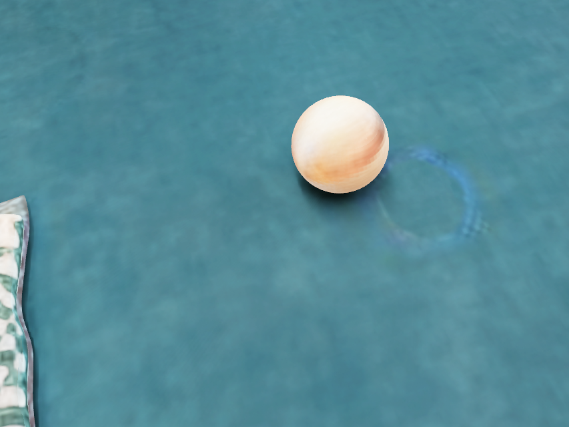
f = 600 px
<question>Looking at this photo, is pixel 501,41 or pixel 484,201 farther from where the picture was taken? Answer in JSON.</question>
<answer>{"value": "pixel 501,41"}</answer>
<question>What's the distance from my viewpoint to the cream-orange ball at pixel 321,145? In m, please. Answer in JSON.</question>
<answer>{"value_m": 0.375}</answer>
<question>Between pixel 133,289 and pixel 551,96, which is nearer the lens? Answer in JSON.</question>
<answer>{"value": "pixel 133,289"}</answer>
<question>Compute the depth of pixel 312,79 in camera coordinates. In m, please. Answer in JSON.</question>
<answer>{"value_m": 0.481}</answer>
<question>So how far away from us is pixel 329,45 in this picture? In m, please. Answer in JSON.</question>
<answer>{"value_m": 0.502}</answer>
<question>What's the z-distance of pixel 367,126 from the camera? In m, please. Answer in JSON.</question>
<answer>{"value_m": 0.376}</answer>
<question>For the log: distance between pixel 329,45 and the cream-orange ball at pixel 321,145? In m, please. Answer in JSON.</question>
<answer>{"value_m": 0.160}</answer>
